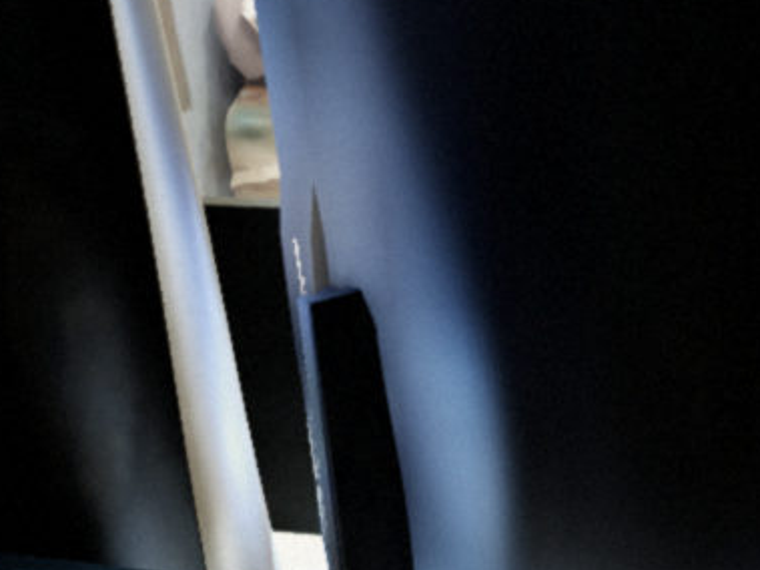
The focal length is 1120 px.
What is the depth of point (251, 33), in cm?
262.0
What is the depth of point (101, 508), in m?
0.770
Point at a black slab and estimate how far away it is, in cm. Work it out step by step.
Position in the image: (329, 328)
Edges: (316, 450), (394, 440)
Span in pixels = sqrt((394 - 316)^2 + (450 - 440)^2) = 79 px
Physical span ≈ 4.7 cm
Distance = focal length * physical span / span in pixels = 1120 * 4.7 / 79 = 66.6 cm
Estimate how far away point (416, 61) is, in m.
0.564
